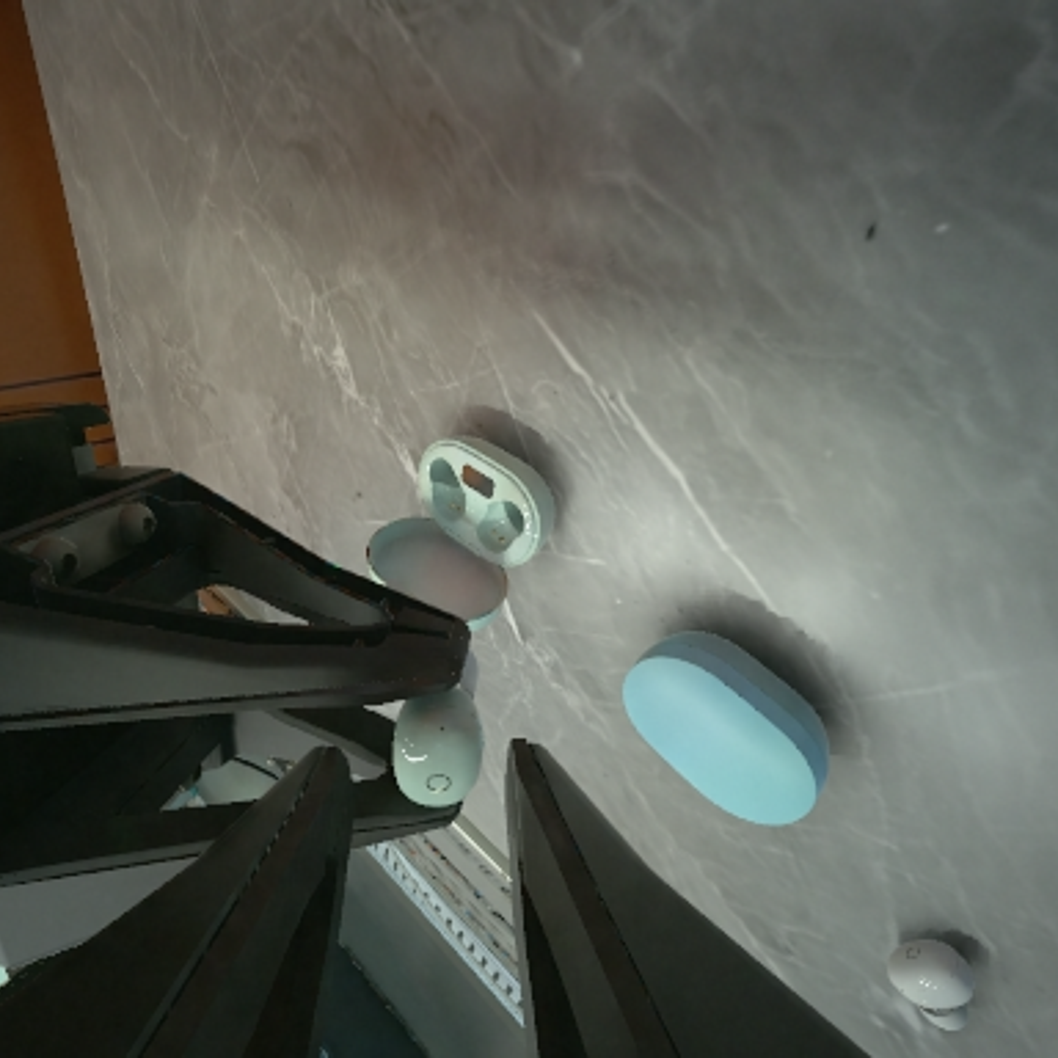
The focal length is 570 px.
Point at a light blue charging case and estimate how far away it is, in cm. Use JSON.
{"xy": [742, 725], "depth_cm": 16.1}
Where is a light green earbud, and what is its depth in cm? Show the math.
Pixel: (453, 731)
Edge pixels: (394, 727), (482, 727)
Size in the image = 482 - 394 = 88 px
Real size ≈ 1.4 cm
Distance from the camera = focal length × real size / size in the image = 570 × 1.4 / 88 = 9.1 cm
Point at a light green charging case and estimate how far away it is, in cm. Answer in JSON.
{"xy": [502, 522], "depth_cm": 21.9}
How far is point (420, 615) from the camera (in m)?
0.103
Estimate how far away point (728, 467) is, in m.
0.166
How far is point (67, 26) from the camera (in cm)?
34.4
